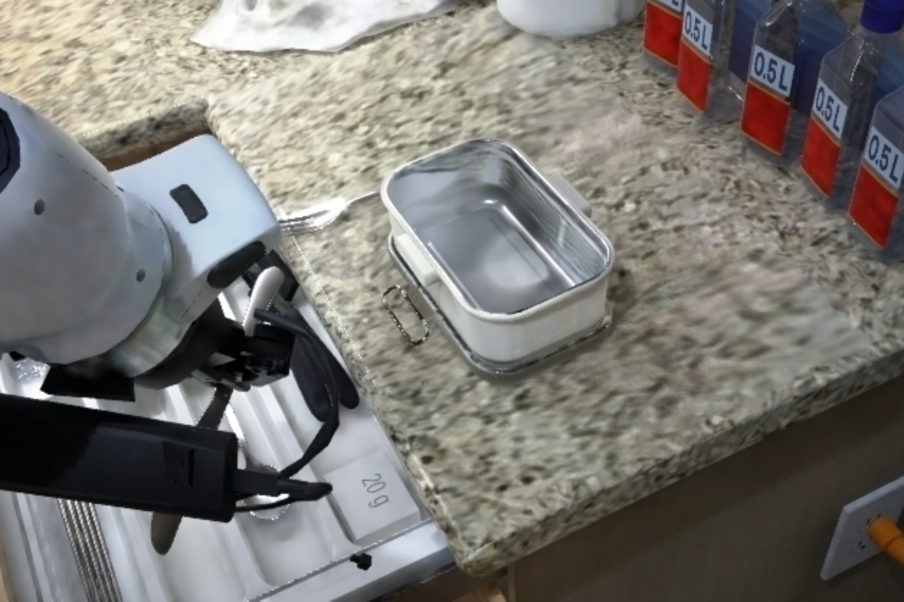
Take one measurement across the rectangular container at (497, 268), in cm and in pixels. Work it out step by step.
Physical size ≈ 13.5 cm
Edges: (430, 293), (575, 189)
Size in the image = sqrt((575 - 430)^2 + (293 - 189)^2) = 178 px
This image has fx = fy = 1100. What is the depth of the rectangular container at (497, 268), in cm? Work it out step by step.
Depth = focal length * physical size / size in the image = 1100 * 13.5 / 178 = 83.4 cm
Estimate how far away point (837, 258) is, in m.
0.86
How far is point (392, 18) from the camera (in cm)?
114.5
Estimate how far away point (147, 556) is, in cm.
80.5
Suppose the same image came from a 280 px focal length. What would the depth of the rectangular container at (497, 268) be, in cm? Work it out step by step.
Depth = focal length * physical size / size in the image = 280 * 13.5 / 178 = 21.2 cm
